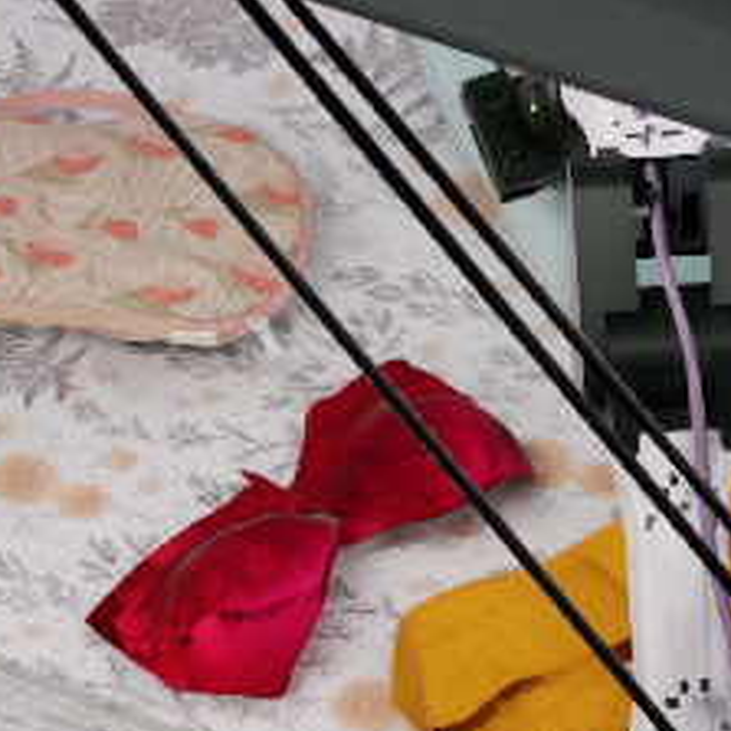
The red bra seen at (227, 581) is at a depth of 2.74 meters.
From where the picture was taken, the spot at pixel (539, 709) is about 2.69 meters away.
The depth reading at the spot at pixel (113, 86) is 3.10 meters.
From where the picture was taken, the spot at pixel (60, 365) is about 2.93 meters away.
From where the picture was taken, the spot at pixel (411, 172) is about 3.04 meters away.
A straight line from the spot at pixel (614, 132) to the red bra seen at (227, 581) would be 0.41 meters long.
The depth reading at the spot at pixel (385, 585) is 2.80 meters.
